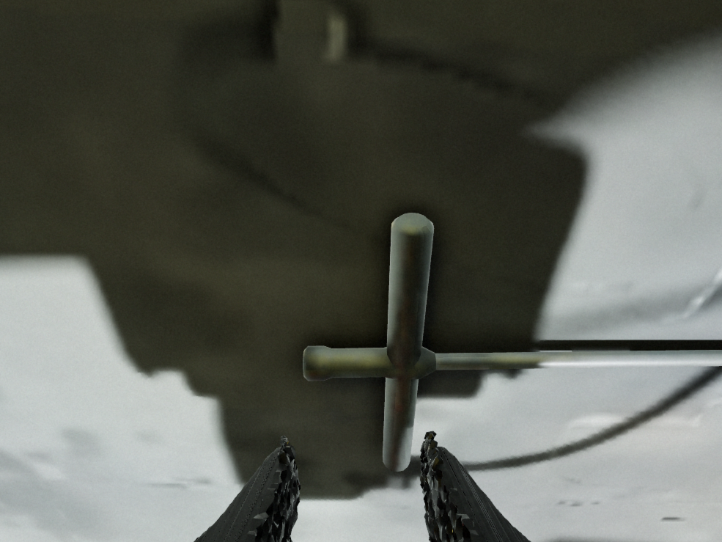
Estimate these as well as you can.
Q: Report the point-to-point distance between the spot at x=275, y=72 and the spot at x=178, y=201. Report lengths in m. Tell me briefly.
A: Approximately 0.034 m.
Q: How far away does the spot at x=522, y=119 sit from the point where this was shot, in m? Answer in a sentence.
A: Its depth is about 0.088 m.
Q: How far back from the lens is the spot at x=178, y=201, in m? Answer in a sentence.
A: It's about 0.099 m away.
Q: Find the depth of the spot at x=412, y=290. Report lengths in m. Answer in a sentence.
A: The spot at x=412, y=290 sits about 0.101 m away.
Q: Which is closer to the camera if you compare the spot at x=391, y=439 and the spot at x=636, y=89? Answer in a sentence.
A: The spot at x=636, y=89 is closest.
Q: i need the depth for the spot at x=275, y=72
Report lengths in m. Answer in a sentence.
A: The depth is 0.083 m.
